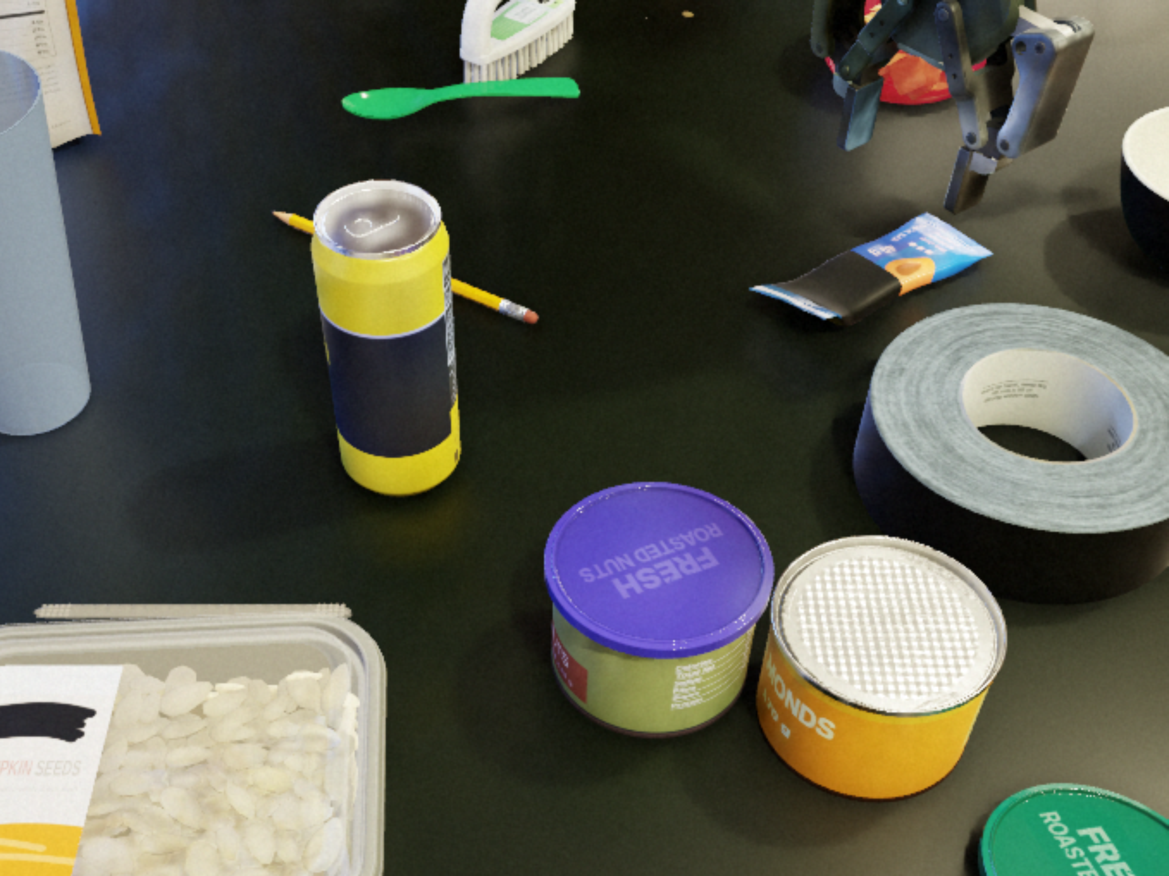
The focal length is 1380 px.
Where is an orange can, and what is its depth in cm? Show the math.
Position in the image: (877, 670)
Edges: (822, 791), (921, 544)
Size in pixels = √((921 - 822)² + (791 - 544)²) = 266 px
Actual size ≈ 10.6 cm
Distance from the camera = focal length · actual size / size in pixels = 1380 · 10.6 / 266 = 55.0 cm
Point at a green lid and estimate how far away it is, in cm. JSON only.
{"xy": [1070, 861], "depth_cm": 51.3}
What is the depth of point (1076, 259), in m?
0.783
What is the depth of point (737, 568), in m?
0.545
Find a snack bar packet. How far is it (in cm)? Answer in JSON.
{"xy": [849, 289], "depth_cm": 74.4}
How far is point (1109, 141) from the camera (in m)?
0.865
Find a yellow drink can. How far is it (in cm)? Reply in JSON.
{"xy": [408, 314], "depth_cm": 57.8}
